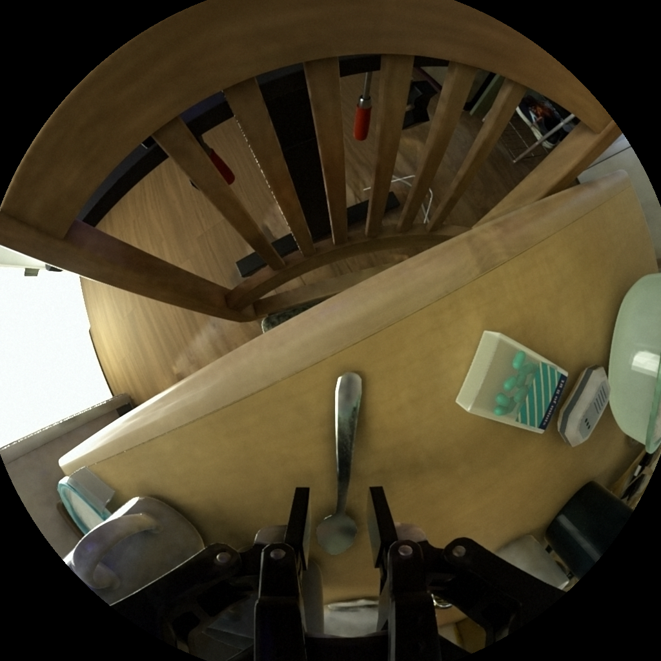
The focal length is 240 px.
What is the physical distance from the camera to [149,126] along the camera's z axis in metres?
0.07

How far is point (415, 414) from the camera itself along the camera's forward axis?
0.12 m

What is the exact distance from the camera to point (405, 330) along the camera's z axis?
116 mm

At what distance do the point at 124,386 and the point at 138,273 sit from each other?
1.28 m

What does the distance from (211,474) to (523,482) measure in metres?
0.23

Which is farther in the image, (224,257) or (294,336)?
(224,257)

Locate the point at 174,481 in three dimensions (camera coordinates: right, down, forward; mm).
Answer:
(-115, 112, 130)

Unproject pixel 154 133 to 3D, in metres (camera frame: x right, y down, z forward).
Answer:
(-0.095, -0.107, 0.076)

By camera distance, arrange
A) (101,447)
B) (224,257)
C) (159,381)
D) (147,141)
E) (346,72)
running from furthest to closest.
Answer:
(159,381)
(224,257)
(101,447)
(346,72)
(147,141)

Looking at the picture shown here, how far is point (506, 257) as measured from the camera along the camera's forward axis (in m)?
0.11

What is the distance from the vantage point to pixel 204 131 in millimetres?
119

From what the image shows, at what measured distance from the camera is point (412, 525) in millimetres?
72

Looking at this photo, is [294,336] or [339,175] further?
[339,175]

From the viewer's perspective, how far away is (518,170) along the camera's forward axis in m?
0.80

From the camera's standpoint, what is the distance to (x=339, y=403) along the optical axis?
11.7cm

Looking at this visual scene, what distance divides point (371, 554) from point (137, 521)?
17.1 cm

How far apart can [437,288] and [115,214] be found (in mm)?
1602
